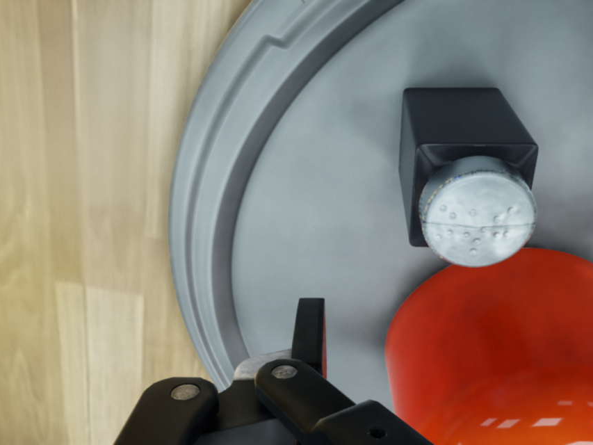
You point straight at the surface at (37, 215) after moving 163 millimetres left and 7 millimetres up.
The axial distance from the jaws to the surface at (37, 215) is 80 millimetres.
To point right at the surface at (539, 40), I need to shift 33 millimetres right and 78 millimetres up.
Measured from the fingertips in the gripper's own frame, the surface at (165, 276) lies 112 millimetres left, 23 millimetres down and 87 millimetres forward.
